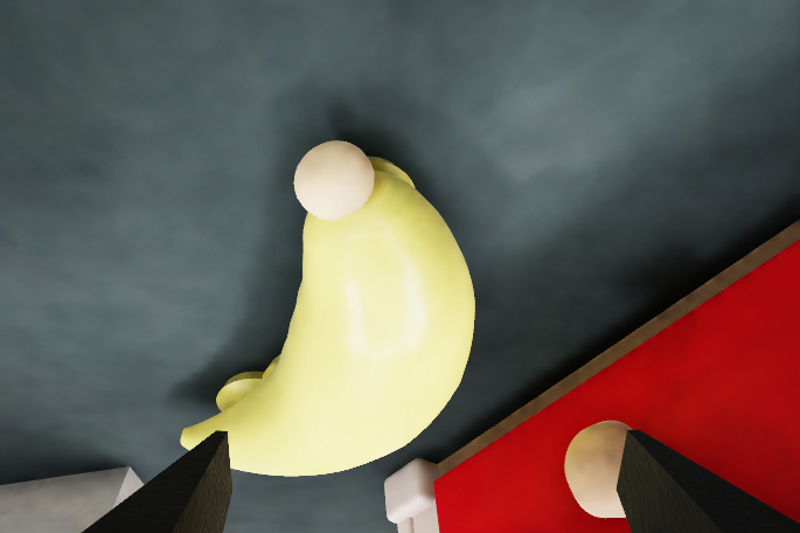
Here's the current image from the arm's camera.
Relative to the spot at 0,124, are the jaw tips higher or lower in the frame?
Lower.
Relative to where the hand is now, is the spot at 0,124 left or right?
Left.
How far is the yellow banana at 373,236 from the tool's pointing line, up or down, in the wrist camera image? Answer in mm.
Up 21 millimeters.
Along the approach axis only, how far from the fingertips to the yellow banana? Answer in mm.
27 millimeters.
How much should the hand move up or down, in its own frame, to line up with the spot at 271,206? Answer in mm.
Up 17 millimeters.
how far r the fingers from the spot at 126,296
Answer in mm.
79 millimeters.
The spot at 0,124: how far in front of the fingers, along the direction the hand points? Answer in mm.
41 millimeters.
